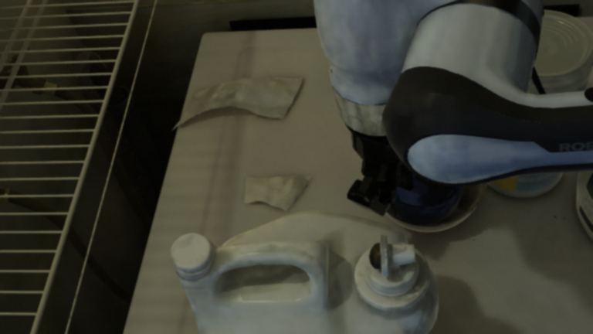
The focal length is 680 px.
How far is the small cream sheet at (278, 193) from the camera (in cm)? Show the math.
True size ~ 7.7 cm
Edge pixels: (244, 193), (300, 193)
Size in the image = 300 - 244 = 56 px
Distance = focal length * true size / size in the image = 680 * 7.7 / 56 = 93.5 cm
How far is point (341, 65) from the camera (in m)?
0.561
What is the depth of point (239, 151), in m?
0.972
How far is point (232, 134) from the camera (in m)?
0.993
